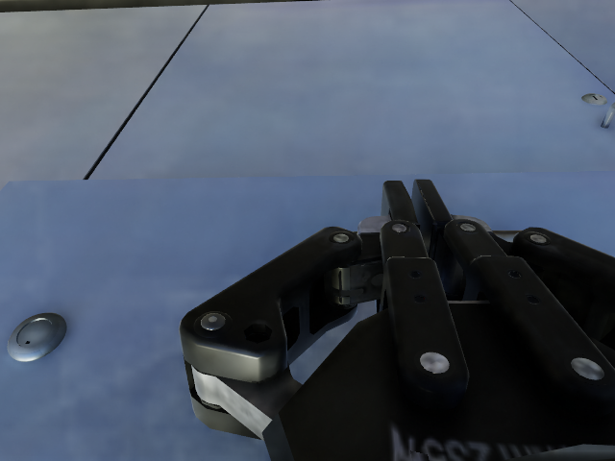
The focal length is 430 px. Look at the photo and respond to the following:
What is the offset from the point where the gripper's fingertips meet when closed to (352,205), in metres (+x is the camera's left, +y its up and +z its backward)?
(0.015, 0.003, -0.061)

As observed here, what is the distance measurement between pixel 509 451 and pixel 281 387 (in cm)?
4.2

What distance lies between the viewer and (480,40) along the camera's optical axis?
54.2 centimetres

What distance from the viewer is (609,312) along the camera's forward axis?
10.6cm

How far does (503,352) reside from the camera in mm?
87

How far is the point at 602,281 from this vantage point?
0.106 meters

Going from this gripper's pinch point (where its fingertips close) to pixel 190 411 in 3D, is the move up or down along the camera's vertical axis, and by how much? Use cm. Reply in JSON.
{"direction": "down", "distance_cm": 7.6}

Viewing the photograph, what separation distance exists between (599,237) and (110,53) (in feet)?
1.937

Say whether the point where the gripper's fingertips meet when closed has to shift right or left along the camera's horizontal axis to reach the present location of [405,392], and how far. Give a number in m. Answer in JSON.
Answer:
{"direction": "left", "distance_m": 0.022}

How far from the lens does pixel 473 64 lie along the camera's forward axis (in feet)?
1.600

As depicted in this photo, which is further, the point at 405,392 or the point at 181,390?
the point at 181,390

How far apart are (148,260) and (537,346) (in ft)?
0.581

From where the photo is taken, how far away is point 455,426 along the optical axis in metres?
0.072

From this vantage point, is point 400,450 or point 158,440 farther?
point 158,440

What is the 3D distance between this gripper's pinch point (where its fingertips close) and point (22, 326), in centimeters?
16.6

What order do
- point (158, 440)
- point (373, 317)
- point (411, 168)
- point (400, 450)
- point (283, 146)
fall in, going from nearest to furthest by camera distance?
point (400, 450) < point (373, 317) < point (158, 440) < point (411, 168) < point (283, 146)

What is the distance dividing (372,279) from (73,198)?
0.660 feet

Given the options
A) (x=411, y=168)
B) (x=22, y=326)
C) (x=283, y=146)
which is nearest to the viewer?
(x=22, y=326)

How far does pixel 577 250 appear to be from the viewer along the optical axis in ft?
0.377

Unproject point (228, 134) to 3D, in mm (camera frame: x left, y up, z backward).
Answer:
(74, 89, -395)

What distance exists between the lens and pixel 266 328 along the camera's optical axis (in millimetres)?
91

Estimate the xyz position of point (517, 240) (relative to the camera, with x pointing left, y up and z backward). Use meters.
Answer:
(-0.060, -0.003, -0.121)

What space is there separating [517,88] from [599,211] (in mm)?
265

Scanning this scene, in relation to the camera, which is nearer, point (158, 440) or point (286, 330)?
point (286, 330)

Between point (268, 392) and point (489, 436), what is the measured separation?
41 mm

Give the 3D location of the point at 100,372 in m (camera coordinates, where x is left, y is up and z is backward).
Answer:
(0.080, -0.055, -0.165)

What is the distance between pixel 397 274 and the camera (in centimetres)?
9.9
